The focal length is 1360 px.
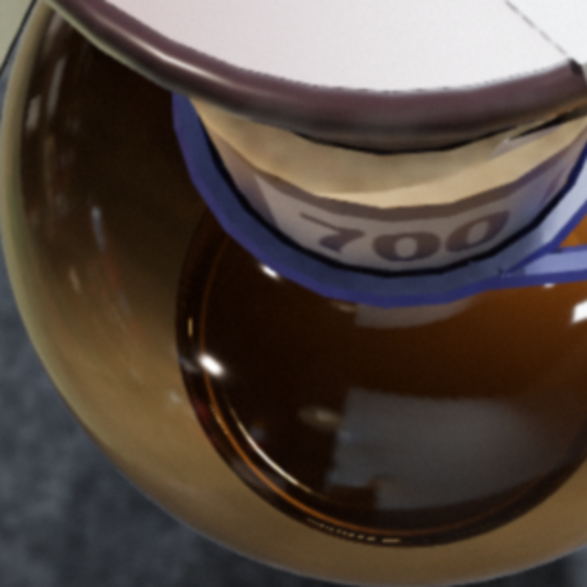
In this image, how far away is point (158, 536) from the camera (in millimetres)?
293

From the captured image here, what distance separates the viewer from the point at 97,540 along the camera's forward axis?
0.294 meters

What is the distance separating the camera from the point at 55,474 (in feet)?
0.974

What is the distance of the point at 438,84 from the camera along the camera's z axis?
2.17 inches

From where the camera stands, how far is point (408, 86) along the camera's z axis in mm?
55

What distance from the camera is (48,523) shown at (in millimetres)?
296

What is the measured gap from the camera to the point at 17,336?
302 mm
